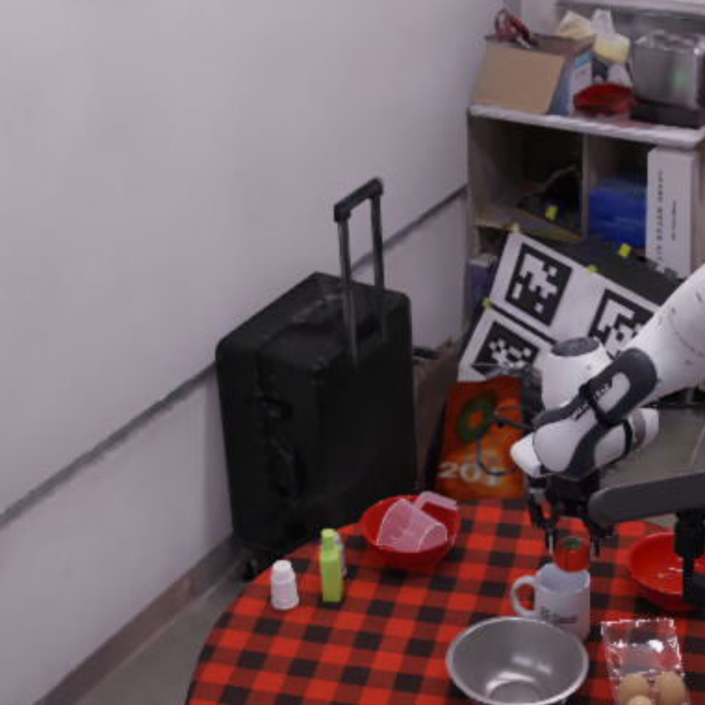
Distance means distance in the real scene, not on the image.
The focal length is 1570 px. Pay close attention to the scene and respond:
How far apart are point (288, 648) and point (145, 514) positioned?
1156mm

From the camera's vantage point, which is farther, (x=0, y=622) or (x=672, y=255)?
(x=672, y=255)

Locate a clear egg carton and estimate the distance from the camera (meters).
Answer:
[642,653], 2.288 meters

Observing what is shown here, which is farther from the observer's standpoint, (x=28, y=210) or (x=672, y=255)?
(x=672, y=255)

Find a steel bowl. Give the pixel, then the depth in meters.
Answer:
(538, 655), 2.281 meters

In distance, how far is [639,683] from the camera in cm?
216.3

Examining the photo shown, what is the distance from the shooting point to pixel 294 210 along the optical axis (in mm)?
3685

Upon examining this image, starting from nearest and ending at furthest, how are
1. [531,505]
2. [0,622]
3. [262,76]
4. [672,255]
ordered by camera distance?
[531,505] < [0,622] < [262,76] < [672,255]

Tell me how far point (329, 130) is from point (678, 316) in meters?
1.997

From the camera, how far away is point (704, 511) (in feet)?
4.371

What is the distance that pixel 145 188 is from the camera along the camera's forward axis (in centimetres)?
319.9

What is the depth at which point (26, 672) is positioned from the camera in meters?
3.239

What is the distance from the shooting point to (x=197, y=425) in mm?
3565

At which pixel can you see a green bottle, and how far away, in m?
(333, 563), 2.430 m

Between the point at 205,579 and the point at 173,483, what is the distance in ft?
1.025

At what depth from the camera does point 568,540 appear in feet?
7.536

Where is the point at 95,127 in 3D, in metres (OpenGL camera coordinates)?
(-0.496, 0.436, -3.029)

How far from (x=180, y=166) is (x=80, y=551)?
83.4cm

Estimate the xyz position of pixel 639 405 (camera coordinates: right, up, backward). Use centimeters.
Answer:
(35.5, -6.6, -193.4)

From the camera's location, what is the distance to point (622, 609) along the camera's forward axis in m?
2.411
